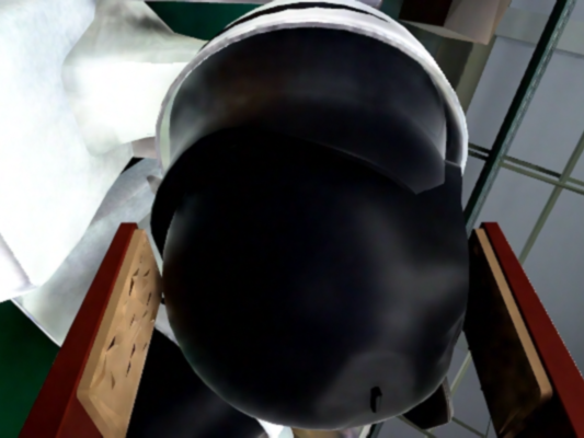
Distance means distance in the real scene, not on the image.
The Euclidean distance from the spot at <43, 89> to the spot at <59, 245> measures 6 cm.
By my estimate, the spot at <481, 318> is 9 cm from the camera.
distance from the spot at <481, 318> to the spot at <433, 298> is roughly 2 cm
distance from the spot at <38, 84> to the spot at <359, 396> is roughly 15 cm
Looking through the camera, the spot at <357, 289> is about 8 cm away.
